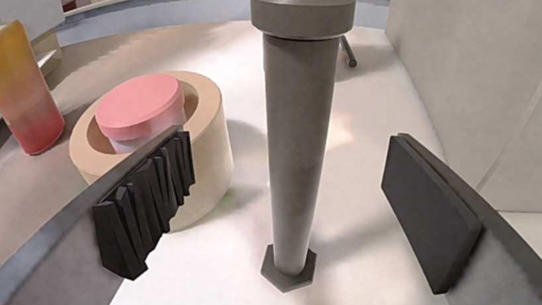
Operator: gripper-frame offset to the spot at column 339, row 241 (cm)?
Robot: 3.2 cm right, 7.8 cm down and 5.0 cm forward.
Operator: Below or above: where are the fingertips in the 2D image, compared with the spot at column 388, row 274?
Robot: In the 2D image, the fingertips are above the spot at column 388, row 274.
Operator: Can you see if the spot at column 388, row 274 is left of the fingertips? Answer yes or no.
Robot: No.
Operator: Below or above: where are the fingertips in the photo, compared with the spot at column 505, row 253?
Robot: In the photo, the fingertips are above the spot at column 505, row 253.
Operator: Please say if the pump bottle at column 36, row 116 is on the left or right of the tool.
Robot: It's left for the pump bottle at column 36, row 116.
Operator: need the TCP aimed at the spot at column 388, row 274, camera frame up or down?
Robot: Down, in the camera frame.
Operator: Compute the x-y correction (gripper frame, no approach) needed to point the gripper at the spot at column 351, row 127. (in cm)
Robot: Move 5.5 cm right and 3.7 cm down.
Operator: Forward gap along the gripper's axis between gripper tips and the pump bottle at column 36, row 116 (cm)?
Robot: About 10.6 cm.
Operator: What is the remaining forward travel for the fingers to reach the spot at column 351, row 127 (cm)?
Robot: 15.6 cm or so.
